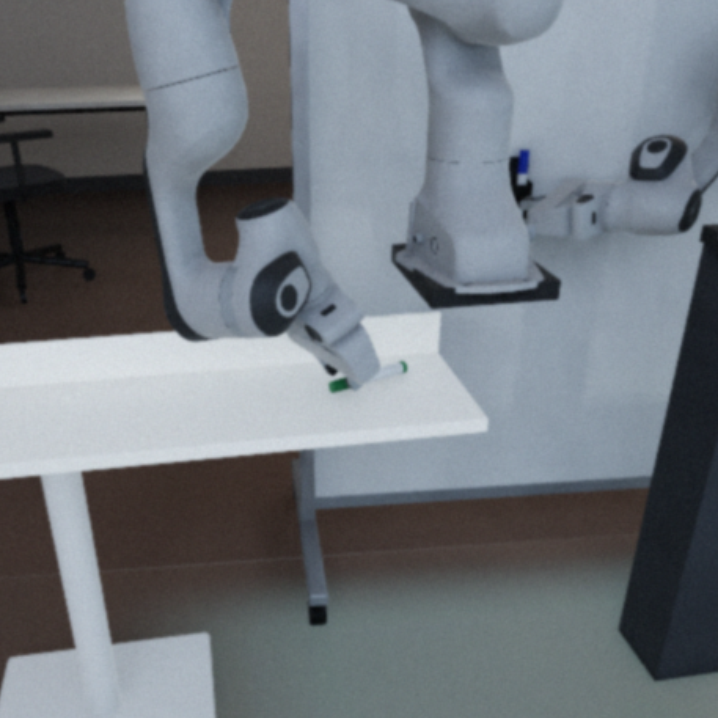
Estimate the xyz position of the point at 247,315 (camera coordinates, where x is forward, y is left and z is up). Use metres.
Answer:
(0.925, 0.131, 0.051)

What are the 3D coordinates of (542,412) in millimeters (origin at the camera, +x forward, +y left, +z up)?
(1771, -405, -119)

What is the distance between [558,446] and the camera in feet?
5.959

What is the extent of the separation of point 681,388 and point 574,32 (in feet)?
2.137

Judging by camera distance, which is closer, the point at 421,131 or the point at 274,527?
the point at 421,131

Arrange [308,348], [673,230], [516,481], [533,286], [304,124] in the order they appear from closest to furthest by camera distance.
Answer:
[533,286] → [308,348] → [673,230] → [304,124] → [516,481]

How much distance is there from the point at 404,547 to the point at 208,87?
4.305 feet

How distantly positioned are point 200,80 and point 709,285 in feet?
2.887

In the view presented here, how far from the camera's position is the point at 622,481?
1880mm

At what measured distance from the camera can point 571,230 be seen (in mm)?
1398

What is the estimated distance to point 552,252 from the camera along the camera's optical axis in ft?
5.304

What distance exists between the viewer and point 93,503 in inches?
79.61

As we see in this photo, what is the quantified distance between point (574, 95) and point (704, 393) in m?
0.588

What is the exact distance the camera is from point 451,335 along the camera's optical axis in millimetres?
1660

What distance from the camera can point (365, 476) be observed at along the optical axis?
5.823 ft

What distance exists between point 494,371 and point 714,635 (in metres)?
0.655

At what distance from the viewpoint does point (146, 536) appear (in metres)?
1.900

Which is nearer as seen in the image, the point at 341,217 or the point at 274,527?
the point at 341,217

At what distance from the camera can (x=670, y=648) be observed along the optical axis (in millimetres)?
1495

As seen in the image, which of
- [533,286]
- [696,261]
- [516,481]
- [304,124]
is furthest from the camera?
[516,481]

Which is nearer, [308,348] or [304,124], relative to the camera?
[308,348]

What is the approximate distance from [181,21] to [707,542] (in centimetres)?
118.3

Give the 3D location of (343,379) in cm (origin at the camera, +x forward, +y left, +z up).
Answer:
(115.4, 2.3, -3.0)
